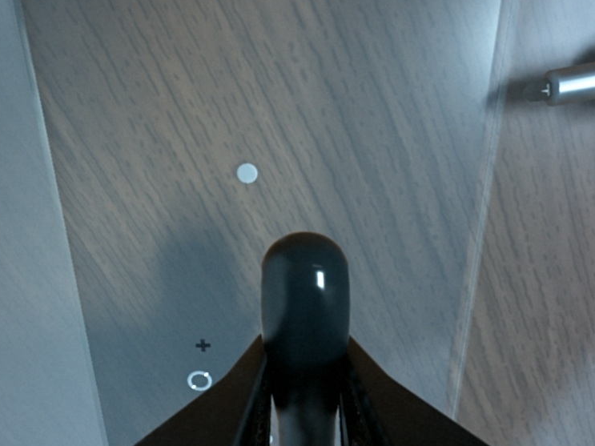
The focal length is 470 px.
| depth diff the spot at column 300, row 369 - the spot at column 217, row 394 | 2 cm. |
| estimated depth of the black screwdriver at pixel column 287, row 300 | 11 cm. |
| straight-line distance the spot at column 300, row 369 to the spot at column 269, row 275 | 3 cm. |
| measured depth of the spot at column 219, row 407 | 9 cm. |
